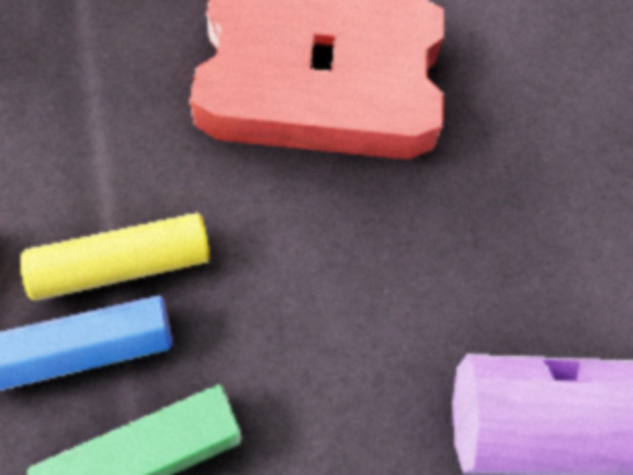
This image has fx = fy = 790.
The round peg located at (x=54, y=280) has a width of 1.5 centimetres.
Of the red notched block located at (x=340, y=112) and the hex peg located at (x=17, y=367), the more distant from the viewpoint is the red notched block.
From one end to the other, the round peg located at (x=54, y=280) is roughly 5.3 centimetres.
